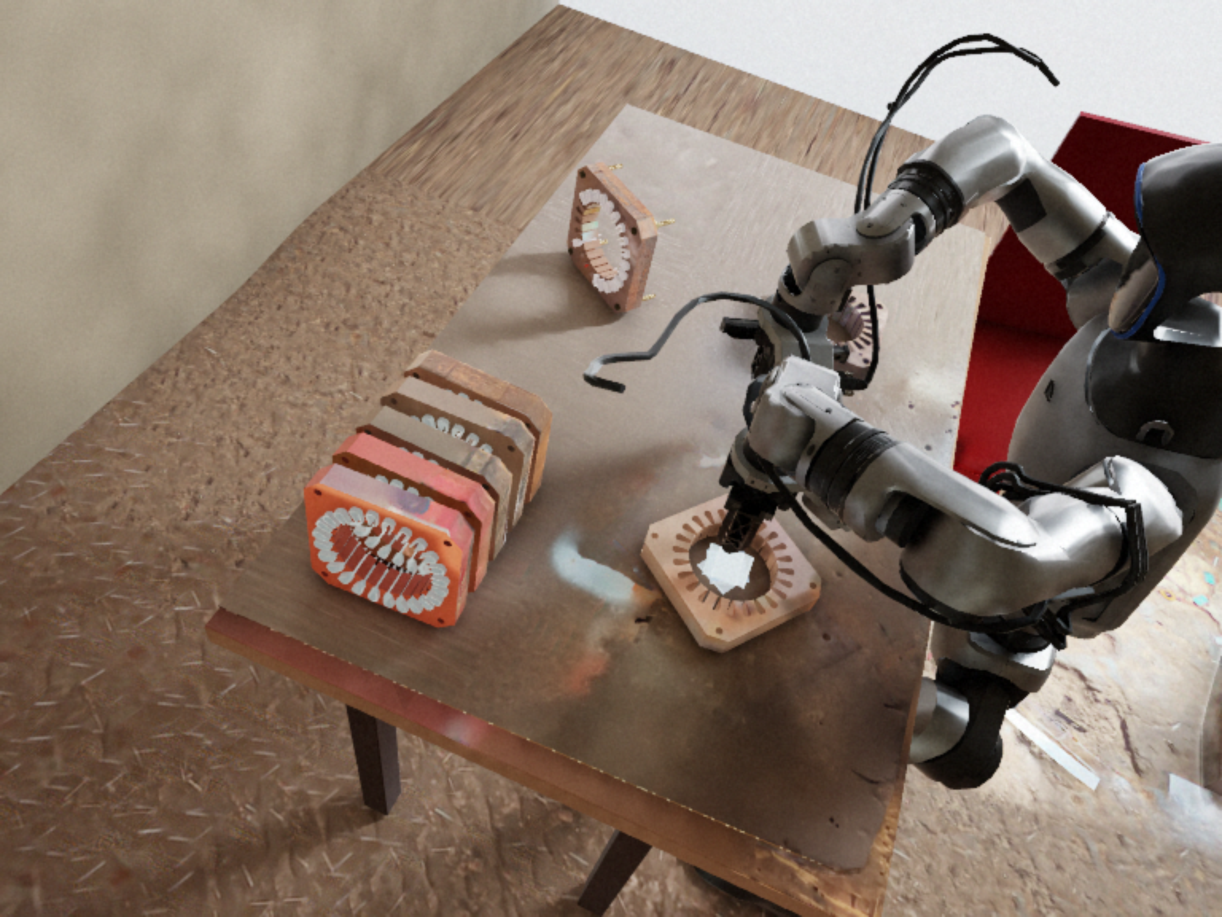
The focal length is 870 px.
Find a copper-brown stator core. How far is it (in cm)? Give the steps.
Pixel: (597, 271)
Edges: (609, 305), (627, 188)
Apparent span = √((627 - 609)² + (305 - 188)²) = 118 px
Real span ≈ 13.5 cm
Depth = focal length × real span / apparent span = 870 × 13.5 / 118 = 99.5 cm
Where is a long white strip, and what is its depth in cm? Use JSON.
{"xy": [1028, 726], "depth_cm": 170.8}
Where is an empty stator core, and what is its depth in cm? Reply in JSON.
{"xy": [802, 594], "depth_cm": 76.9}
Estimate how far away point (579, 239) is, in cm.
100.2
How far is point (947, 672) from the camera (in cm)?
97.3
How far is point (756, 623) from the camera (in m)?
0.744
